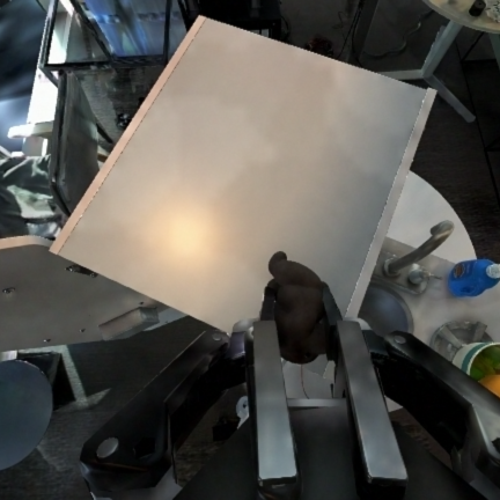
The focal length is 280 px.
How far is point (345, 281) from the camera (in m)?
0.23
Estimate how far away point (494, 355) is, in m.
0.51
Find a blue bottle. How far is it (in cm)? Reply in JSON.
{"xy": [460, 282], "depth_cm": 55.4}
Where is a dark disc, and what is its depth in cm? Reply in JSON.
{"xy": [9, 418], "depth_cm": 129.6}
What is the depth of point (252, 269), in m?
0.23
